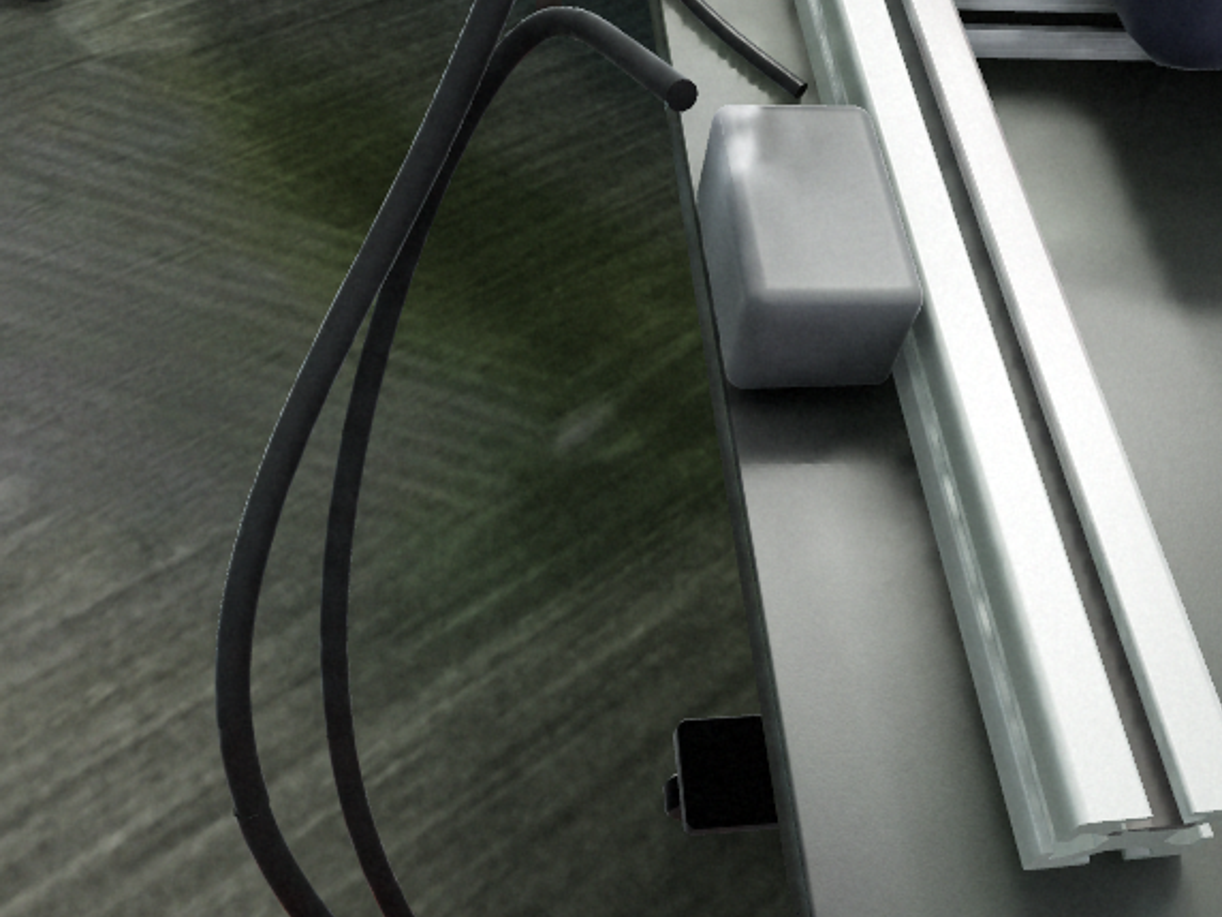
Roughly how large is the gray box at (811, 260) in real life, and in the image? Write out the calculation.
True span: about 7.7 cm
Endpoints: (786, 104), (832, 386)
Apparent span = sqrt((832 - 786)^2 + (386 - 104)^2) = 286 px
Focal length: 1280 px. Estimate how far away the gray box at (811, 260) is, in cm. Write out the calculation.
Distance from the camera = focal length * true span / apparent span = 1280 * 7.7 / 286 = 34.5 cm
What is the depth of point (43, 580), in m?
1.066
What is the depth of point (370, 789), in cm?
100.0
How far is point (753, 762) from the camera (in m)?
0.955
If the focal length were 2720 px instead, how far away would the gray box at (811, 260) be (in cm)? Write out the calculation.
Distance from the camera = focal length * true span / apparent span = 2720 * 7.7 / 286 = 73.2 cm
